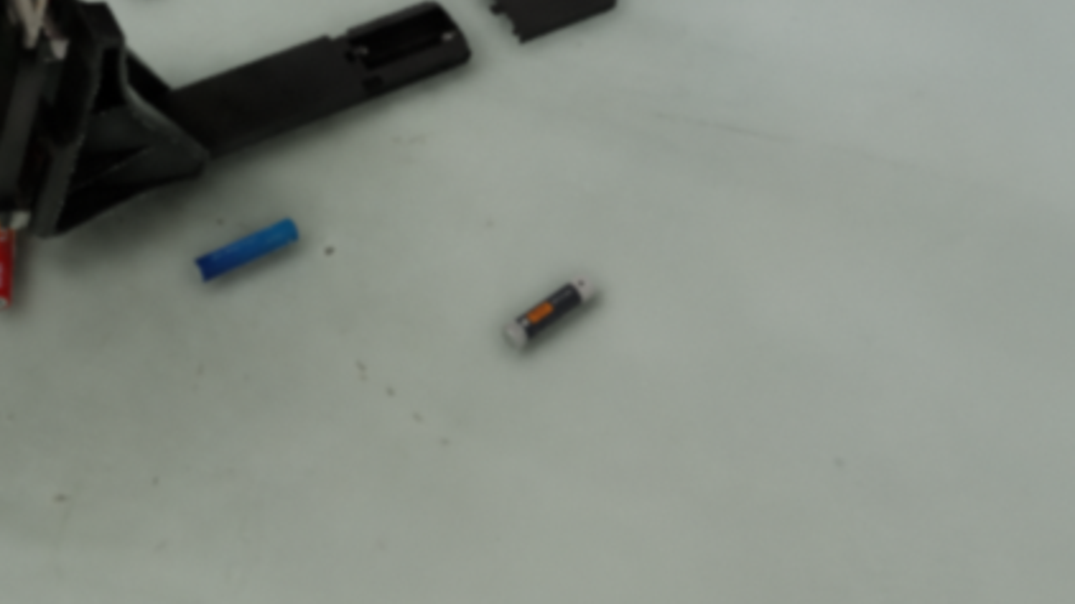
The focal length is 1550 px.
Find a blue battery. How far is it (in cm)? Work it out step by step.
Position in the image: (207, 266)
Edge pixels: (196, 272), (297, 227)
Size in pixels = sqrt((297 - 196)^2 + (272 - 227)^2) = 111 px
Actual size ≈ 4.5 cm
Distance from the camera = focal length * actual size / size in pixels = 1550 * 4.5 / 111 = 62.8 cm
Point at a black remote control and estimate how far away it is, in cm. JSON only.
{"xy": [222, 118], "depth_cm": 66.1}
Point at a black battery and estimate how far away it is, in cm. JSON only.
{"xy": [556, 312], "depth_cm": 61.7}
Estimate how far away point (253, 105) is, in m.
0.667
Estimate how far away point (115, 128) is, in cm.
60.4
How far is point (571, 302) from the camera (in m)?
0.621
